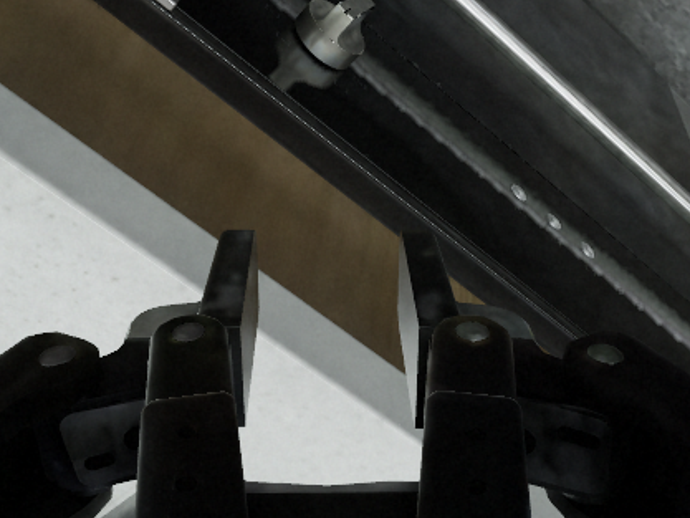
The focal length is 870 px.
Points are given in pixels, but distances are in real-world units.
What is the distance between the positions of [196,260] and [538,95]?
0.418 m

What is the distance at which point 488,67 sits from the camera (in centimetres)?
60.6

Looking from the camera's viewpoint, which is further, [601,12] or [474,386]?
[601,12]

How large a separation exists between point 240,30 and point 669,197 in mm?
334

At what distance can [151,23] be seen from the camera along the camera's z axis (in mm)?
378

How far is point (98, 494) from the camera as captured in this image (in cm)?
13.3

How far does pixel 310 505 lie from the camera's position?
104 millimetres

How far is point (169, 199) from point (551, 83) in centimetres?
29.9

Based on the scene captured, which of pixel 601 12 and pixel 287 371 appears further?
pixel 601 12

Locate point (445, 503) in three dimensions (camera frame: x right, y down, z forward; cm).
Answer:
(1.1, 2.6, 9.4)

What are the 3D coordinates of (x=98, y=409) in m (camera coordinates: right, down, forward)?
(-0.035, 0.021, 0.125)

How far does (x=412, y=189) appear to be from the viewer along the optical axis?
0.423m

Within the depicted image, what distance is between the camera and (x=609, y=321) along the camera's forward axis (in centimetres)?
49.4

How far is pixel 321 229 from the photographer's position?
39.9cm

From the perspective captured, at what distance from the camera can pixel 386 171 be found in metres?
0.415

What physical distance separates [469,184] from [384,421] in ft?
0.616

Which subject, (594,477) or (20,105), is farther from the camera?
(20,105)

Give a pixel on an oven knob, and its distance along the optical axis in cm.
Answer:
[330,30], 42.0 cm
